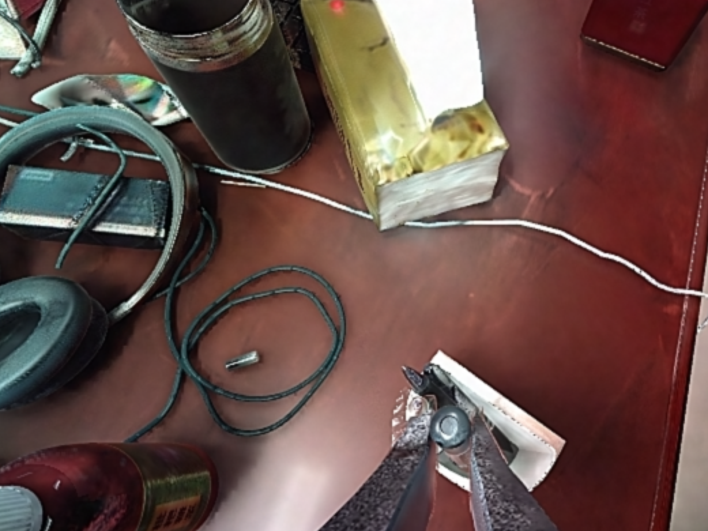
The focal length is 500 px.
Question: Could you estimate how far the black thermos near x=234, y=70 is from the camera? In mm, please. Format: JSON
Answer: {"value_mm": 331}

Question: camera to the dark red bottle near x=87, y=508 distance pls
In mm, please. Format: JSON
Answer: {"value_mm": 246}

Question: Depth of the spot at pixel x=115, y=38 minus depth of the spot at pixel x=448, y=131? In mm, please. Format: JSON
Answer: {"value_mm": 169}

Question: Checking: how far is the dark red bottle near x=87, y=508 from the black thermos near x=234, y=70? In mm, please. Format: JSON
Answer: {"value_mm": 238}

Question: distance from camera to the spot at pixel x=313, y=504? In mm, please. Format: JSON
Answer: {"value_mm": 357}

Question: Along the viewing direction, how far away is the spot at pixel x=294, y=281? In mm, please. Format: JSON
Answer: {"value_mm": 409}

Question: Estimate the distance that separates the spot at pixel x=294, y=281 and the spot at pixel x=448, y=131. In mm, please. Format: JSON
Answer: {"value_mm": 165}

